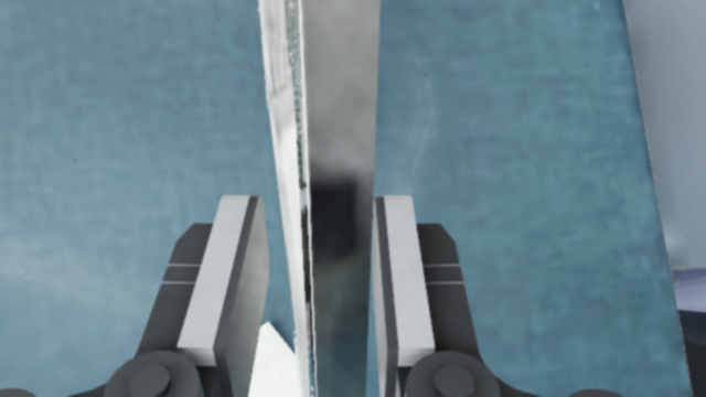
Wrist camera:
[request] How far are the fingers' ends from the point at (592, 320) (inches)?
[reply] 12.9 in.
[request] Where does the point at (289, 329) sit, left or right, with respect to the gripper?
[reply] Left.
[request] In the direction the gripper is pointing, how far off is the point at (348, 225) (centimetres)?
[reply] 0.5 cm.
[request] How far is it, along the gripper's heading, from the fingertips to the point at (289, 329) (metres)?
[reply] 0.165 m.
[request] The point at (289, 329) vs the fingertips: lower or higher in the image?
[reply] Lower.
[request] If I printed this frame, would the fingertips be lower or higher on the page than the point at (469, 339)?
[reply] Higher.
